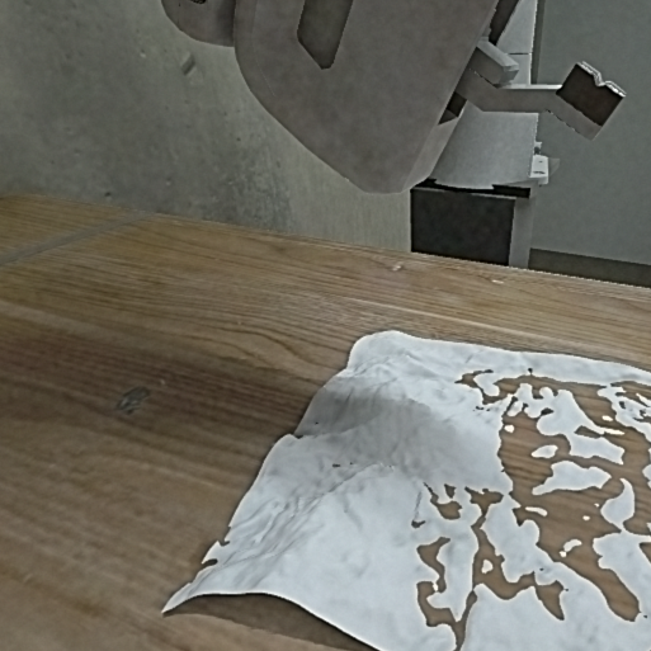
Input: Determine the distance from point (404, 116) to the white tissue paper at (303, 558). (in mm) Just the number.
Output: 151
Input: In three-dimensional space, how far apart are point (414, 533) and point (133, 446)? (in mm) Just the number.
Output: 140
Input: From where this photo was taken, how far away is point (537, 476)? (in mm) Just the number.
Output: 192
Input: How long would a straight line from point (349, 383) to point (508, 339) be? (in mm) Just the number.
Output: 112
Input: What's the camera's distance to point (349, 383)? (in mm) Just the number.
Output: 259
